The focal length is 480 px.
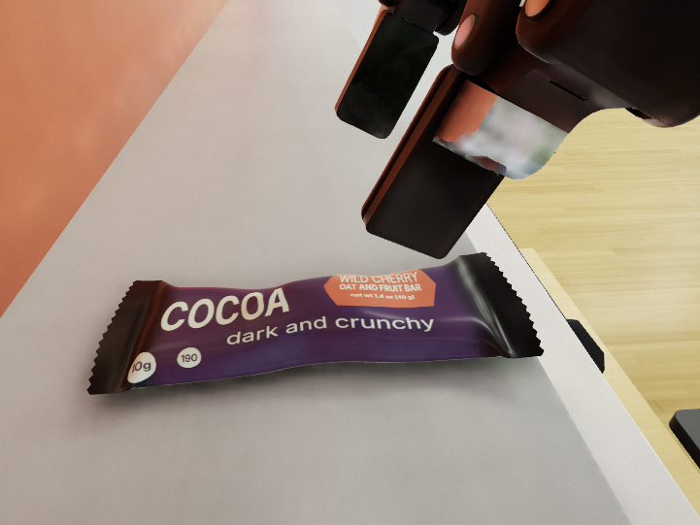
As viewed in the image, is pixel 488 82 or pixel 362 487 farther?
pixel 362 487

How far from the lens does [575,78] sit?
69 millimetres

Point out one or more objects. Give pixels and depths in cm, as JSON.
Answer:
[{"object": "purple snack bar", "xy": [302, 328], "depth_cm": 15.4}]

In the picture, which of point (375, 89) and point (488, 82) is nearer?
point (488, 82)

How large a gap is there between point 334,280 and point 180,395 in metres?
0.064

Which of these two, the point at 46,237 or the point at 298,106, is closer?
the point at 46,237

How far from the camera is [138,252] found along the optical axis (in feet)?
0.718

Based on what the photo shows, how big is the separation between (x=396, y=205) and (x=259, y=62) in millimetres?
461

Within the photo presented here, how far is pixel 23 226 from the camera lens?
202 millimetres

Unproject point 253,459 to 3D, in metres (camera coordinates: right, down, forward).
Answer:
(-0.027, 0.056, 0.135)

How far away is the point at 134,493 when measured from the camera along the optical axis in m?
0.127

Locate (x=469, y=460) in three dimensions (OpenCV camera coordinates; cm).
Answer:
(3.3, 5.4, 13.5)

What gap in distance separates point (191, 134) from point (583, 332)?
891 mm

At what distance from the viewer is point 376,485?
12.9 centimetres

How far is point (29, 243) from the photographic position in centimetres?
20.6

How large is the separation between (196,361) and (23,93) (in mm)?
154

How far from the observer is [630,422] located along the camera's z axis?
757mm

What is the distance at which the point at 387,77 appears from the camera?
0.521ft
